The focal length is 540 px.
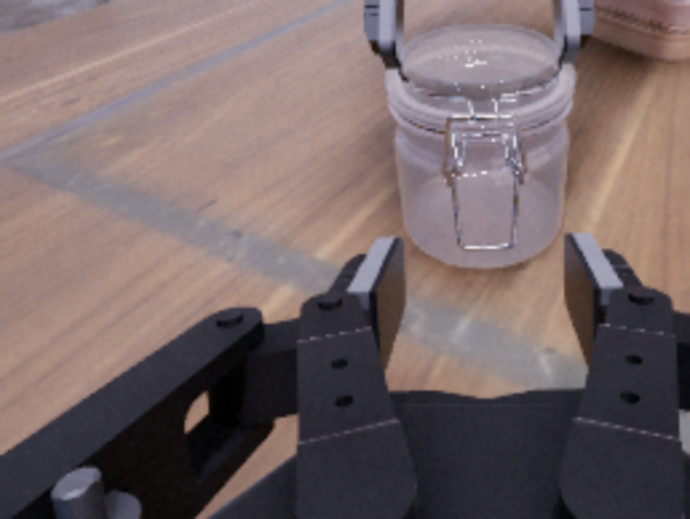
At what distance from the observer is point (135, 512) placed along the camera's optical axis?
0.088 metres

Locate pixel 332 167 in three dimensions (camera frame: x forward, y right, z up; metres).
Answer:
(0.321, -0.001, 0.059)

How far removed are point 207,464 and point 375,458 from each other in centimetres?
5.5

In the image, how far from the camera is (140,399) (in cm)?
9.7

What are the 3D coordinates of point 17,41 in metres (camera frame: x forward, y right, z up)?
(0.584, -0.308, 0.228)

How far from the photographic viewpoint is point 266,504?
0.075 meters

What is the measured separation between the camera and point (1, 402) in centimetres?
24.2

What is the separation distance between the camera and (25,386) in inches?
9.65

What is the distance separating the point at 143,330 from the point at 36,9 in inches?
20.66

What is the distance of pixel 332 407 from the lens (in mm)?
79

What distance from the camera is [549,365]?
19.8 cm

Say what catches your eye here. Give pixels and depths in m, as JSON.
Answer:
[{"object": "clear container", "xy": [501, 97], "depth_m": 0.180}]

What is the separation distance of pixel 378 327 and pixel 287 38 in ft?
1.449

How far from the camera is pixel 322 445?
0.226 feet
